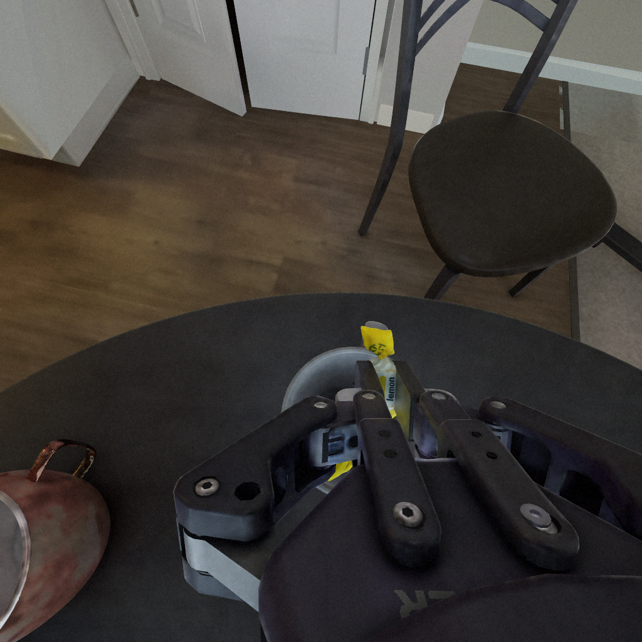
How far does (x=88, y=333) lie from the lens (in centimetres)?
110.6

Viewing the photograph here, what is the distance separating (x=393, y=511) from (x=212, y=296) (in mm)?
1169

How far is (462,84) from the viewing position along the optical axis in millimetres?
1602

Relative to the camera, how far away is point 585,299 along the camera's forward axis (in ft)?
3.932

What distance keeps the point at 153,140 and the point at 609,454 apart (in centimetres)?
172.4

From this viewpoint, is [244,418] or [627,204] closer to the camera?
[244,418]

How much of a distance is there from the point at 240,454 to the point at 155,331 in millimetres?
281

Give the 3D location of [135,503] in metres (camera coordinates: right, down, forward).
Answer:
(-0.151, 0.149, 0.279)

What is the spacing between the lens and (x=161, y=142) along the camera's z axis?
1.420 m

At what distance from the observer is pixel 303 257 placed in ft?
4.043

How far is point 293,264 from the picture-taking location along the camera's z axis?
1.221m

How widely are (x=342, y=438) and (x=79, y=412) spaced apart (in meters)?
0.293

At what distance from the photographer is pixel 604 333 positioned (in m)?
1.153

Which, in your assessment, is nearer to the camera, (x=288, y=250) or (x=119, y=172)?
(x=288, y=250)

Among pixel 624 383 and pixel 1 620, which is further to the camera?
pixel 624 383

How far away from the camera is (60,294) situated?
1153mm

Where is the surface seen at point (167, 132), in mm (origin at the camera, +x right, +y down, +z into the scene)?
(-645, -790, 1440)

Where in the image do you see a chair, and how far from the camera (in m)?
[483, 207], 0.765 m
